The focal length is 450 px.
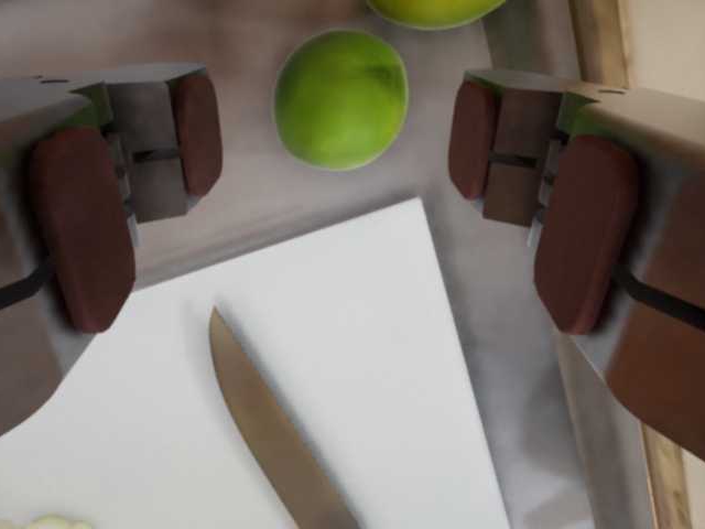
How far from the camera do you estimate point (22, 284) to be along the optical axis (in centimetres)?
5.8

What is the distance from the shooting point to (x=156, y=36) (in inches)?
7.70

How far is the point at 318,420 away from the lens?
24.8cm

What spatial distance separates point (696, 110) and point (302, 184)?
16.4 centimetres

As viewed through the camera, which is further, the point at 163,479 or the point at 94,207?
the point at 163,479

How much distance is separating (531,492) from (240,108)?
0.275m

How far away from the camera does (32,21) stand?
7.62 inches

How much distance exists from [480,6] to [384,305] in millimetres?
134

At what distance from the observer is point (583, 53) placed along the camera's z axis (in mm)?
203

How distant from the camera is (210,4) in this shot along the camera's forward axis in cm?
19.2

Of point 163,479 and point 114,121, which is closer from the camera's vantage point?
point 114,121

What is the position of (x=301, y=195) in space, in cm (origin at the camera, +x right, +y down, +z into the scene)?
(-2.5, -3.4, 21.8)

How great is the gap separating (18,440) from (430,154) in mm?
277

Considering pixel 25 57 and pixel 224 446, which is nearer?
pixel 25 57

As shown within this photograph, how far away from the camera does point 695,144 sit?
53mm

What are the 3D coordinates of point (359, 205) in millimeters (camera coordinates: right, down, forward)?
(3, -29, 219)

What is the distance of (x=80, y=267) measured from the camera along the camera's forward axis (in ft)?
0.204
